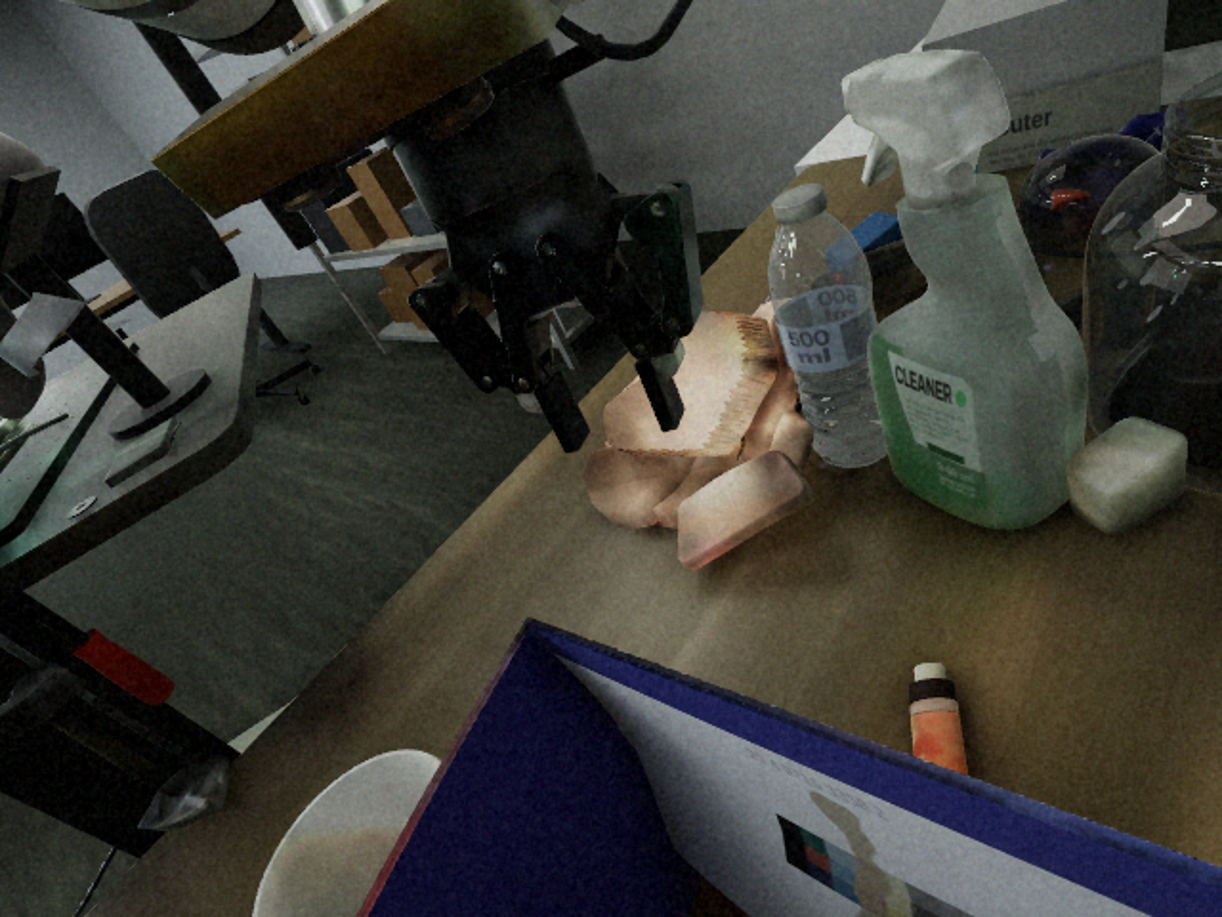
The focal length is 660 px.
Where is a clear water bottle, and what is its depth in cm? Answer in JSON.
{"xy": [825, 342], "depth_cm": 41.7}
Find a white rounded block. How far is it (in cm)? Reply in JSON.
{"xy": [1106, 469], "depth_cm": 35.4}
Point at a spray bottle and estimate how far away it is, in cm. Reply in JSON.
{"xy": [976, 405], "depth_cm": 34.3}
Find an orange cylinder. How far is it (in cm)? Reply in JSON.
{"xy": [930, 700], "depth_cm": 32.3}
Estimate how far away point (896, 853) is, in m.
0.110
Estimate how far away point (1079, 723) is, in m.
0.306
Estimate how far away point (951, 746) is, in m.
0.304
